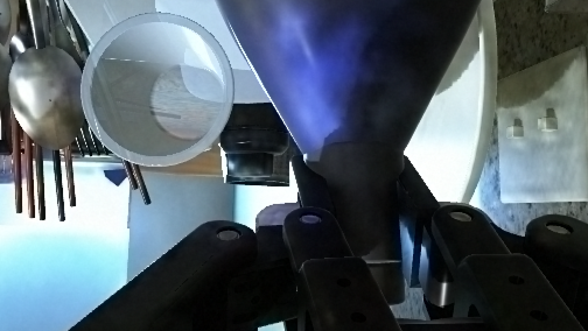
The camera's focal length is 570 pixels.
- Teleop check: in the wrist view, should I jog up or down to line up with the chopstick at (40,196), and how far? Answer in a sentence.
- In the wrist view, the vertical jog that puts the tool tip in line with the chopstick at (40,196) is 12.4 centimetres down.
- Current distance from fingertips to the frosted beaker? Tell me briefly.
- Distance from the fingertips to the frosted beaker: 22.4 centimetres.
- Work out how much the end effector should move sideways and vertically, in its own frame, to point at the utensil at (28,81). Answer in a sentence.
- To line the gripper up with the utensil at (28,81) in its own frame, it should move 15.7 centimetres left and 1.3 centimetres down.
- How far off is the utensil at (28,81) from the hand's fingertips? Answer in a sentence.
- Distance from the claw tips to the utensil at (28,81) is estimated at 23.4 centimetres.
